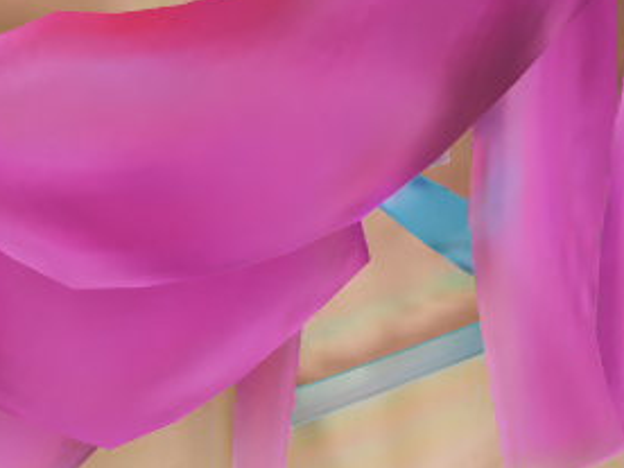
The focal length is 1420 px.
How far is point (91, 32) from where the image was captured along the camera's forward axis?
0.221 ft

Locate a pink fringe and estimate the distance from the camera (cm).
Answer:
[116, 186], 7.0 cm

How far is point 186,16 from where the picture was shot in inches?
2.63

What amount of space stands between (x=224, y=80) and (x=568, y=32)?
0.072 ft

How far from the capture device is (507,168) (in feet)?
0.278

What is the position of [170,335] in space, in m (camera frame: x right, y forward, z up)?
(-0.008, 0.079, -0.006)

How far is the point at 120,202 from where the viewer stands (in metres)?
0.071

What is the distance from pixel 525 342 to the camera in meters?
0.092

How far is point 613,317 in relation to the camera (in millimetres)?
80

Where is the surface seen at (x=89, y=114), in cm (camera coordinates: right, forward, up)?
(-1.1, 6.9, 0.6)

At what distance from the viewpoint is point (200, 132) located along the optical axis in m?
0.069

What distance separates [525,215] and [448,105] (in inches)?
0.76

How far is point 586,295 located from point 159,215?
0.106 feet

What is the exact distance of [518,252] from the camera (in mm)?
88

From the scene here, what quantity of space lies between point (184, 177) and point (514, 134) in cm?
2.3
